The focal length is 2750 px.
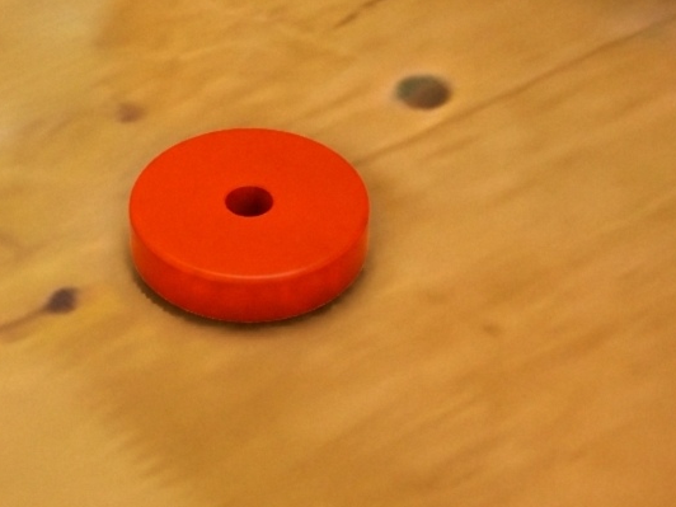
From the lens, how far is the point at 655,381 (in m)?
0.409

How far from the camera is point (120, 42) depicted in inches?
18.50

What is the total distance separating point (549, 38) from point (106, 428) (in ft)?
0.391

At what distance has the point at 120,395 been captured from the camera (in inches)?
15.93

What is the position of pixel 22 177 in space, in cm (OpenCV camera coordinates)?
(-5.1, -1.2, 44.2)

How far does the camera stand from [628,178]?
445mm

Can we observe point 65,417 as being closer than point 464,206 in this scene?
Yes

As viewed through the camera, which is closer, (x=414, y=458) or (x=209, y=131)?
(x=414, y=458)

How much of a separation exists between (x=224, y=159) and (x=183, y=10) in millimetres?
54

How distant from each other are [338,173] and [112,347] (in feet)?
0.152

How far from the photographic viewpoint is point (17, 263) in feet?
1.399

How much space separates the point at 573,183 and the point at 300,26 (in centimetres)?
6.1

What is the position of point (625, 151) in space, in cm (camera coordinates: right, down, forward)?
(4.7, -1.7, 45.0)

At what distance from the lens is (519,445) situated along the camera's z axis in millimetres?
398

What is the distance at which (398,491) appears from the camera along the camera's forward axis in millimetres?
391

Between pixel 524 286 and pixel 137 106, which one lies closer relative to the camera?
pixel 524 286

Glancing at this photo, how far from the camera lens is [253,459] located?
1.296 ft
